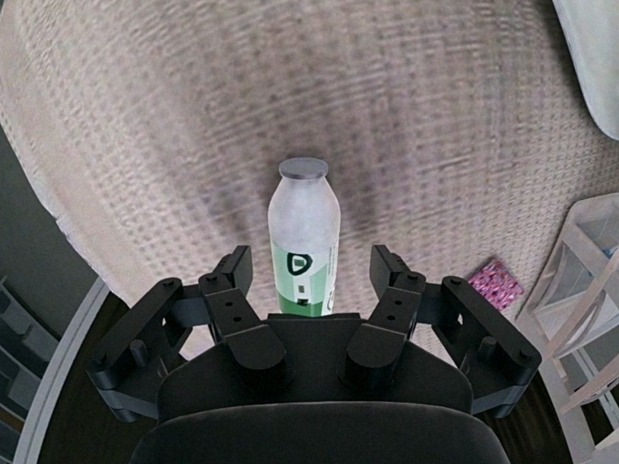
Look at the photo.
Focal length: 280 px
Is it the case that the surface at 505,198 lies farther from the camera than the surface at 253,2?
Yes
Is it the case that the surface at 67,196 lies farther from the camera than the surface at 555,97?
Yes
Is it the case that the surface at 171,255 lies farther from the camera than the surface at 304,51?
Yes
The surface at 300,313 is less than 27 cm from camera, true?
Yes
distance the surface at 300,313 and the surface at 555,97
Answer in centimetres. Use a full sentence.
A straight line from the surface at 300,313 to the surface at 555,97 would be 21.6 cm long.
